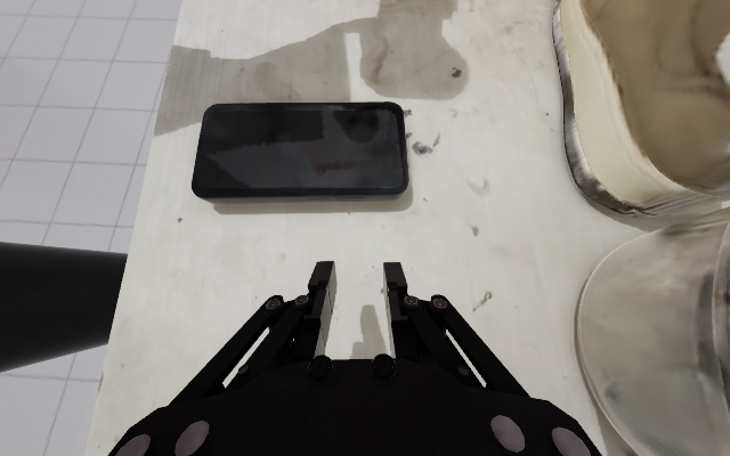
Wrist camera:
Not the length, the width: how wide is the black smartphone? Tell me briefly.
About 0.083 metres.
Along whichever side is longest, how long is the black smartphone? Tell me briefly.
Estimated 0.162 metres.
